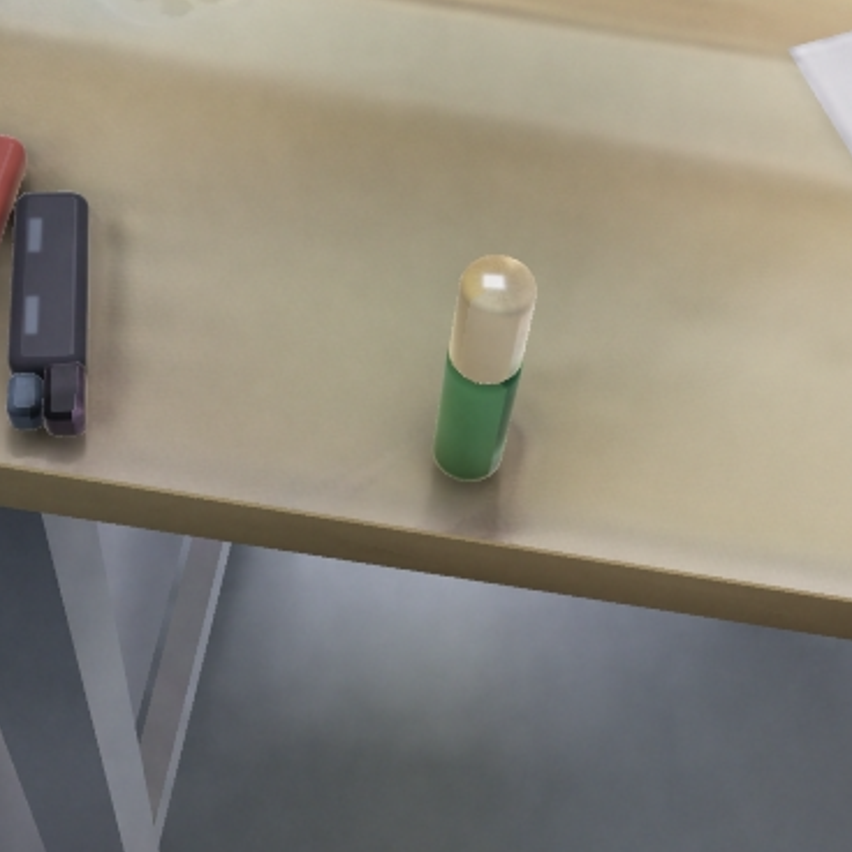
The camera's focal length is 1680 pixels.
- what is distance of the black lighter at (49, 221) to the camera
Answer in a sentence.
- The range from the camera to the black lighter at (49, 221) is 48.1 cm.
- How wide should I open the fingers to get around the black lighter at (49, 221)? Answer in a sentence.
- To grasp the black lighter at (49, 221), the gripper must open about 2.1 cm.
